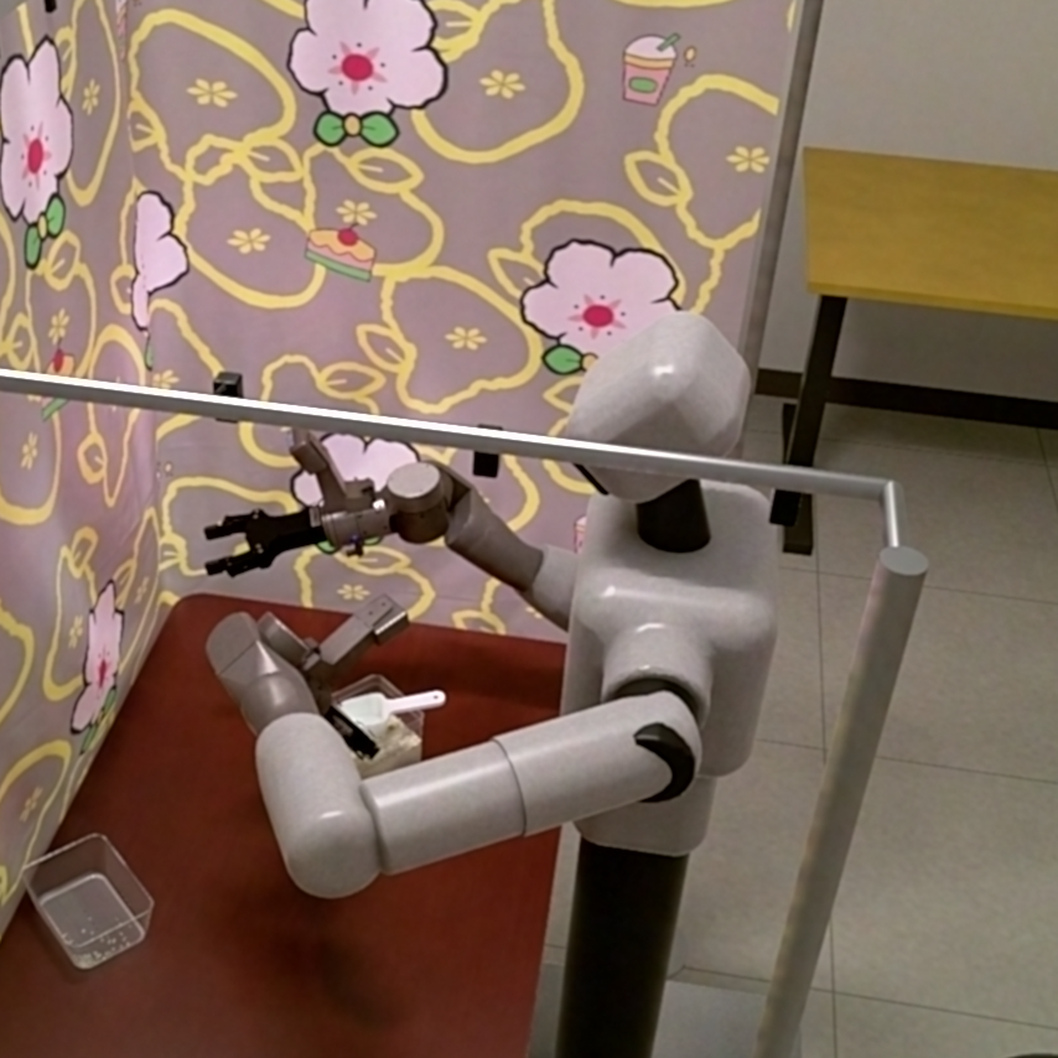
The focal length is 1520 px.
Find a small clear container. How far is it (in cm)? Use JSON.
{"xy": [82, 880], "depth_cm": 177.2}
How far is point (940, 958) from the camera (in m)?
2.646
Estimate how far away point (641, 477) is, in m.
1.400
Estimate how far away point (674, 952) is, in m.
2.623
